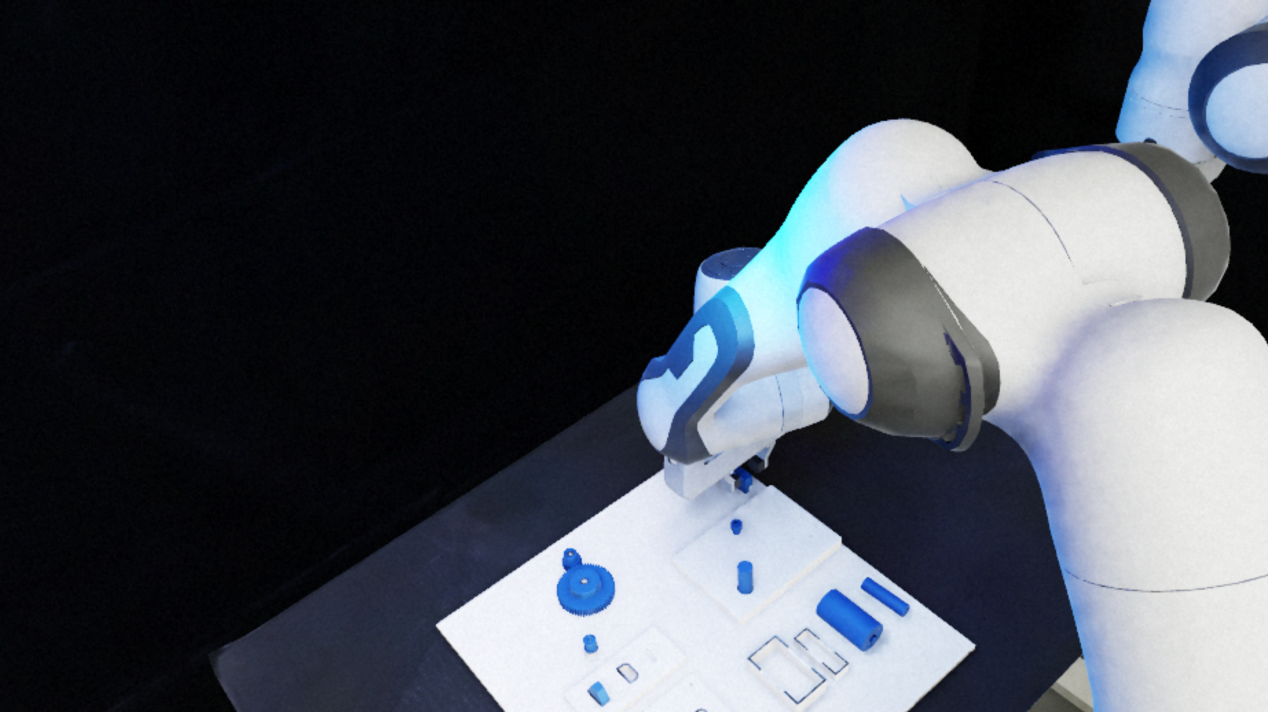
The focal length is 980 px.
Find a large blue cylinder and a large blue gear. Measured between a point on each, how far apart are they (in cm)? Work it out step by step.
Large blue cylinder: at (847, 621), depth ≈ 94.7 cm
Large blue gear: at (597, 601), depth ≈ 101.9 cm
Difference in the image plane ≈ 24.3 cm
Depth difference = 101.9 − 94.7 = 7.2 cm
Total distance = √(difference in the image plane² + depth difference²) = √(24.3² + 7.2²) = 25.3 cm
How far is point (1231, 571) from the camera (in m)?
0.388
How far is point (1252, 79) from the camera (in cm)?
64.5
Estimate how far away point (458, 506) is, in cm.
115.7
